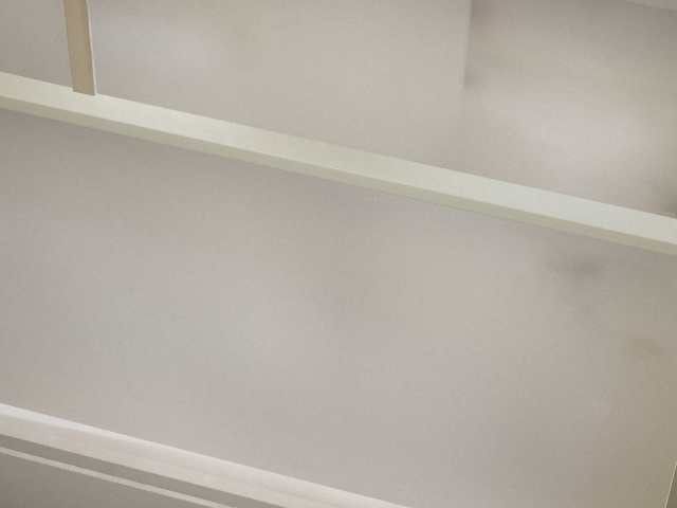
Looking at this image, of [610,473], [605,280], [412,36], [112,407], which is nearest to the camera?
[412,36]

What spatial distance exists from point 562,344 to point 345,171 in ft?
0.49

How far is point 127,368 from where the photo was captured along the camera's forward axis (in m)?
1.04

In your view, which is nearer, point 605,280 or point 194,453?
point 605,280

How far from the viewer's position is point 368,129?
0.85m

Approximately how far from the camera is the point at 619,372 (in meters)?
0.92

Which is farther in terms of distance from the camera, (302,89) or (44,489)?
(44,489)

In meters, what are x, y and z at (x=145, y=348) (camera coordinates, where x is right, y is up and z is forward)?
(-0.106, -0.052, 1.019)

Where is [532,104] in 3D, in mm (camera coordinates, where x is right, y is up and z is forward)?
(85, 66, 814)

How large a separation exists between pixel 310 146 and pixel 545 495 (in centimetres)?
26.1

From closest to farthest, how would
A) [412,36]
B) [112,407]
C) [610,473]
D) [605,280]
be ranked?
[412,36] < [605,280] < [610,473] < [112,407]

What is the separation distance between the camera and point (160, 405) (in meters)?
1.05

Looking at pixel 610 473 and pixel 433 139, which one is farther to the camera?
pixel 610 473

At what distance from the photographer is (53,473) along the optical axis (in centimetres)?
108.3

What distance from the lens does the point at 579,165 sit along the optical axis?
0.83 metres

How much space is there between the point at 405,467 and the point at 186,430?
0.426 ft

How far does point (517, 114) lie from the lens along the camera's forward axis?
32.30 inches

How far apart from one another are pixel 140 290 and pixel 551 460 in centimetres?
23.6

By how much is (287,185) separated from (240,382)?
15.8cm

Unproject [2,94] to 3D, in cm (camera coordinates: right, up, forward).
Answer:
(-16.0, 7.6, 88.5)

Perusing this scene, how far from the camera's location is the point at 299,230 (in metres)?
0.92

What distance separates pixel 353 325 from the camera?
3.130 feet

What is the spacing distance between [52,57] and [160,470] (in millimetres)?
285
